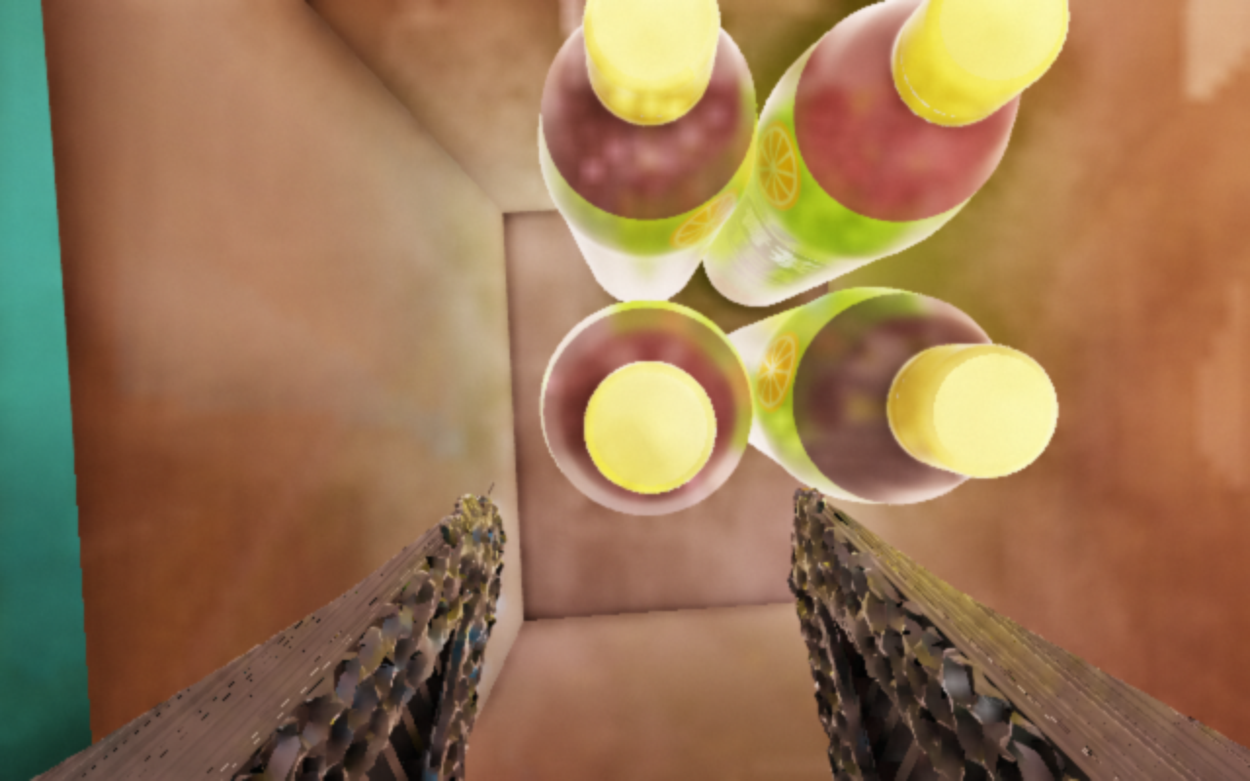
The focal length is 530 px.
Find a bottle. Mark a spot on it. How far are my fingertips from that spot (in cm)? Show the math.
Where the fingertips would meet: at (643, 521), depth ≈ 9.8 cm
Bottle: at (655, 237), depth ≈ 16.9 cm
Forward = object depth − fingertip depth = 16.9 − 9.8 = 7.1 cm
Right of the fingertips ≈ 0.6 cm
Down from the fingertips ≈ -7.4 cm
Straight-line distance = √(forward² + right² + down²) = √(7.1² + 0.6² + (-7.4)²) = 10.3 cm
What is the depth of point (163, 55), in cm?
10.5
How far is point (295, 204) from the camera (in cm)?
14.3
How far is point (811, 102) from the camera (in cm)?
15.0
